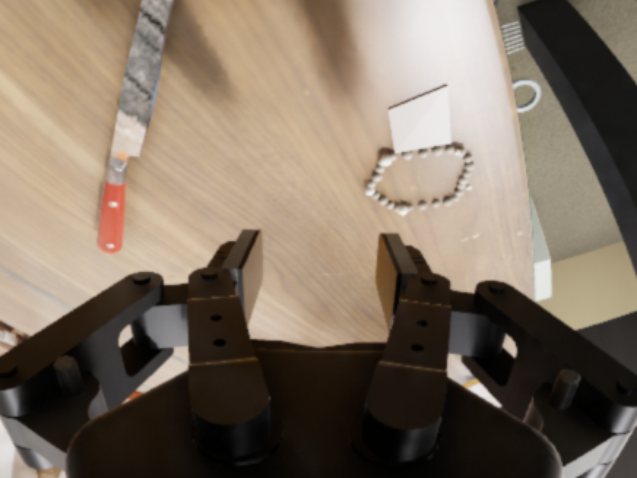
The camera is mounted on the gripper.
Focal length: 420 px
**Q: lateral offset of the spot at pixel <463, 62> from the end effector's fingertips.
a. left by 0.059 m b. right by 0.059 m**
b. right by 0.059 m

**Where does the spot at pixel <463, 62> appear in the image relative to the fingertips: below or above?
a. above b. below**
a. above

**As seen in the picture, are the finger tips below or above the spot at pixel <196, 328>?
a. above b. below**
a. above

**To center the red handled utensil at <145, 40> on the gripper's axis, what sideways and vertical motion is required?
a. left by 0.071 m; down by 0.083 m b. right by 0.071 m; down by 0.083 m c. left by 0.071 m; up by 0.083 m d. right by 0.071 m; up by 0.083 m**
c. left by 0.071 m; up by 0.083 m

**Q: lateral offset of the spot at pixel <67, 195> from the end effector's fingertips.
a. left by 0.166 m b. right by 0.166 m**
a. left by 0.166 m

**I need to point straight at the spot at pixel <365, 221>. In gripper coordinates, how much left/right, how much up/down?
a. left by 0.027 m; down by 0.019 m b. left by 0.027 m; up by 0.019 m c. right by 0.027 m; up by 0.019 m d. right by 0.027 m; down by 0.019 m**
d. right by 0.027 m; down by 0.019 m

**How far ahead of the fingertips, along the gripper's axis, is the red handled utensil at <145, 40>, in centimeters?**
2.0 cm

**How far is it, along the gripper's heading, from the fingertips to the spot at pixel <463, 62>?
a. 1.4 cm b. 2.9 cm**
b. 2.9 cm

